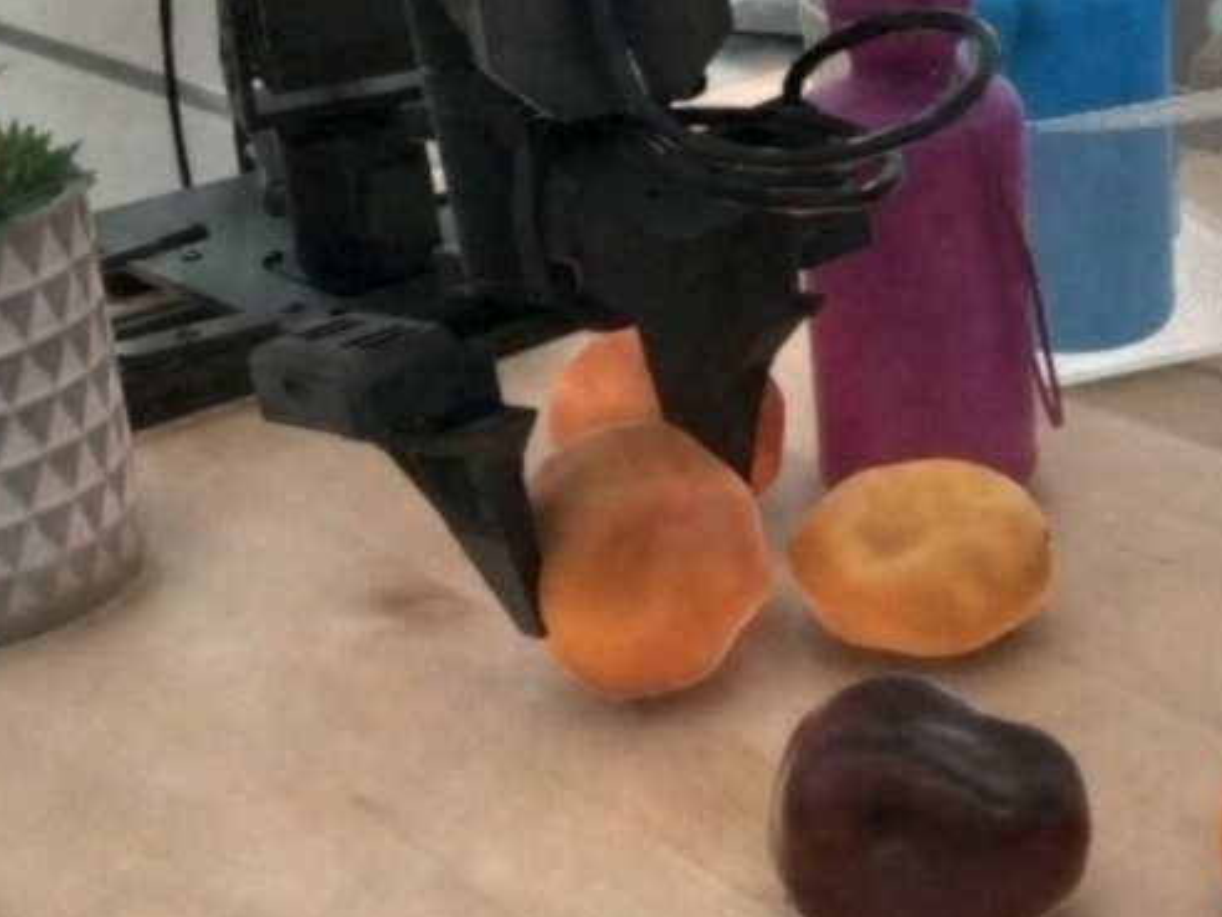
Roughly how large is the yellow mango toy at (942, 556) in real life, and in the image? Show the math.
Physical span: about 7.6 cm
Opposite edges: (792, 581), (1052, 538)
Apparent span = sqrt((1052 - 792)^2 + (581 - 538)^2) = 264 px
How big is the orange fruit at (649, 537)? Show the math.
Physical span: about 7.6 cm
Opposite edges: (642, 420), (660, 692)
Apparent span = sqrt((660 - 642)^2 + (692 - 420)^2) = 273 px
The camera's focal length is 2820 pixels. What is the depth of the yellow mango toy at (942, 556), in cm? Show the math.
Distance = focal length * physical span / apparent span = 2820 * 7.6 / 264 = 81.2 cm
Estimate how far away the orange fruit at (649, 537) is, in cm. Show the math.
Distance = focal length * physical span / apparent span = 2820 * 7.6 / 273 = 78.5 cm
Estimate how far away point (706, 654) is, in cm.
78.2
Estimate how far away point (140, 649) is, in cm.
86.1
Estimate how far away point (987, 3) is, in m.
0.970
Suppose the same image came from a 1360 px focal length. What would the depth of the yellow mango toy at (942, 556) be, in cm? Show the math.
Distance = focal length * physical span / apparent span = 1360 * 7.6 / 264 = 39.2 cm
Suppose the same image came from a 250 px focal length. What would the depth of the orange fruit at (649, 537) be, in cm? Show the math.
Distance = focal length * physical span / apparent span = 250 * 7.6 / 273 = 7.0 cm
